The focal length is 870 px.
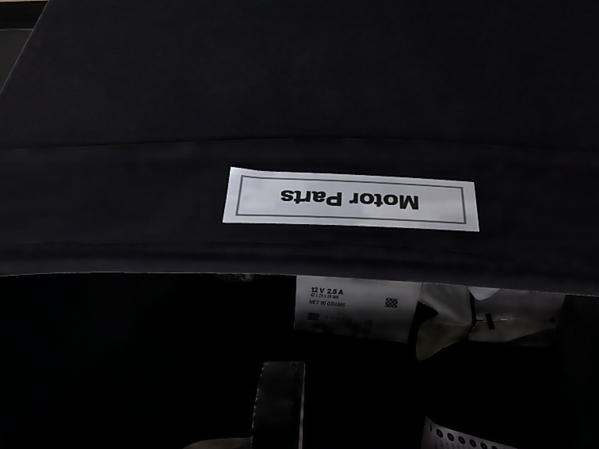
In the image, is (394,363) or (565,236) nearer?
(565,236)

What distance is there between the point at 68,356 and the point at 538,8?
0.296 metres

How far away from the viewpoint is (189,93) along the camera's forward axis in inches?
14.32

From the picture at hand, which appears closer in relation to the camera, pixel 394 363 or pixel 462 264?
pixel 462 264

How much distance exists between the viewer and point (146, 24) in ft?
1.332

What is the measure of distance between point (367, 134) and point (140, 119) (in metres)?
0.093

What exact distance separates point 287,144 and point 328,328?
13.49 inches

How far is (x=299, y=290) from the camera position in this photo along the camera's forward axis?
0.622m

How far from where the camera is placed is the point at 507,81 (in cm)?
36.0

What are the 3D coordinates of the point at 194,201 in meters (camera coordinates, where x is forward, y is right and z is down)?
(0.308, -0.037, -0.008)

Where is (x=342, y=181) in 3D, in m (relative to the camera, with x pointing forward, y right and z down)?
(0.312, 0.015, -0.015)

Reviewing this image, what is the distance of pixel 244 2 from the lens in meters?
0.412

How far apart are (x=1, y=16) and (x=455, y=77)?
397mm

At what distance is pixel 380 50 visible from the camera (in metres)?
0.378

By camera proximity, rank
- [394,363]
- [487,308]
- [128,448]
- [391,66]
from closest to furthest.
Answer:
1. [391,66]
2. [128,448]
3. [487,308]
4. [394,363]

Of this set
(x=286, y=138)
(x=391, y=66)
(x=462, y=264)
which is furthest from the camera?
(x=391, y=66)

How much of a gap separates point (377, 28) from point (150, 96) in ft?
0.348

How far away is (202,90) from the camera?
0.365m

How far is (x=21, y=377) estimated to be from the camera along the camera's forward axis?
404 millimetres

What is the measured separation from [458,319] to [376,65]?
0.266 m

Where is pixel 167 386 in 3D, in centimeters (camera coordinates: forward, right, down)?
(69.2, -10.6, 13.0)

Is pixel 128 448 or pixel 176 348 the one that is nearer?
pixel 128 448

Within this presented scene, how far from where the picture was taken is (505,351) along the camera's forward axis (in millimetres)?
716
